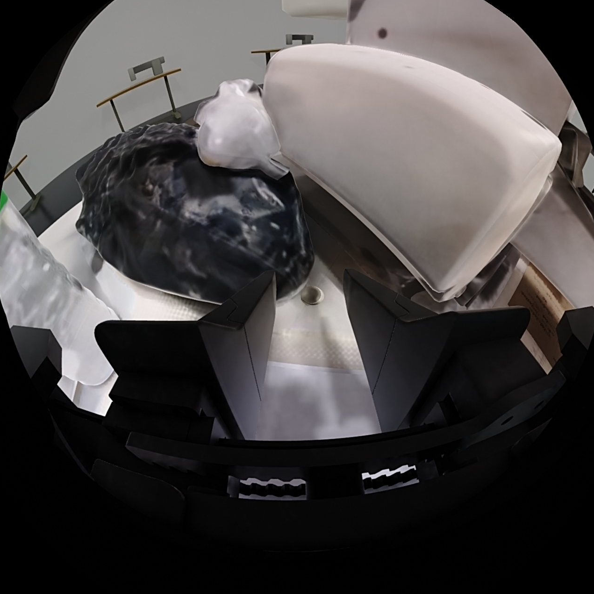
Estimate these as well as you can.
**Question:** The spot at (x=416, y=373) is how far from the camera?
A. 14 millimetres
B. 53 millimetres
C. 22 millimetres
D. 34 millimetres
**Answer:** B

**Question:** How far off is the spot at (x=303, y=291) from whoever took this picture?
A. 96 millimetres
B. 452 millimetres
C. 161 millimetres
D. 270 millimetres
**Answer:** C

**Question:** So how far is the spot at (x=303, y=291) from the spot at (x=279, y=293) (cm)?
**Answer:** 1.9 centimetres

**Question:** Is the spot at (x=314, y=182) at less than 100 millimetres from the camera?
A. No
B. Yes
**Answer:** A

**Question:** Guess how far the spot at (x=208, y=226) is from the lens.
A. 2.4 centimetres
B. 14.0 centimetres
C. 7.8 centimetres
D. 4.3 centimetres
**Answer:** B

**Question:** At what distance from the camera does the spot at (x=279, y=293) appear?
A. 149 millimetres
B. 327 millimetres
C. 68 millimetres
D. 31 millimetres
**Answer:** A

